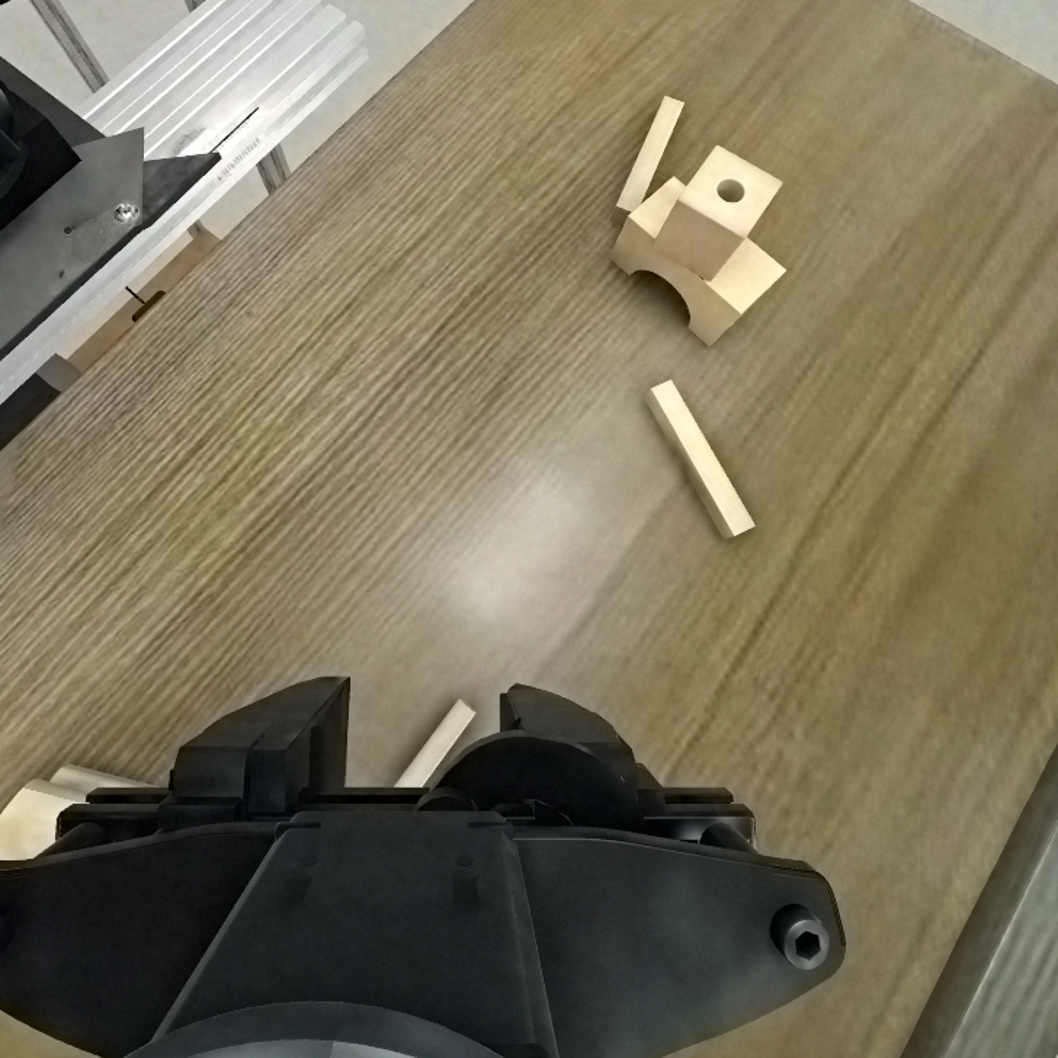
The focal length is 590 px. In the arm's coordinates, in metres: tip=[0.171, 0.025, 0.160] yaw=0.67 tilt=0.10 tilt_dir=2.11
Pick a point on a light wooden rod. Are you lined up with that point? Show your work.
Light wooden rod: at (454, 730)
Going straight down, the gripper lands at: (434, 682)
Offset right in the picture ≈ 0.008 m
Offset up in the picture ≈ -0.015 m
Picture right, in the arm's axes = (cos(yaw), sin(yaw)) = (cos(0.67), sin(0.67)) = (0.784, 0.621)
Picture up, in the arm's axes = (-sin(yaw), cos(yaw)) = (-0.621, 0.784)
Move = offset right × picture right + offset up × picture up = 0.008 × (0.784, 0.621) + (-0.015) × (-0.621, 0.784) = (0.016, -0.007) m
Goal = tip + move = (0.171, 0.025) + (0.016, -0.007) = (0.187, 0.018) m
Distance to move = √(0.016² + (-0.007)²) = 0.017 m
Lined up (within 0.02 m)? 0.017 < 0.02, so yes
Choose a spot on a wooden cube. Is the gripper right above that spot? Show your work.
Wooden cube: at (702, 243)
Going straight down, the gripper lands at: (434, 682)
Offset right in the picture ≈ 0.101 m
Offset up in the picture ≈ 0.163 m
Picture right, in the arm's axes = (cos(yaw), sin(yaw)) = (cos(0.67), sin(0.67)) = (0.784, 0.621)
Picture up, in the arm's axes = (-sin(yaw), cos(yaw)) = (-0.621, 0.784)
Move = offset right × picture right + offset up × picture up = 0.101 × (0.784, 0.621) + 0.163 × (-0.621, 0.784) = (-0.022, 0.191) m
Goal = tip + move = (0.171, 0.025) + (-0.022, 0.191) = (0.149, 0.216) m
Distance to move = √((-0.022)² + 0.191²) = 0.192 m
Lined up (within 0.02 m)? 0.192 ≥ 0.02, so no
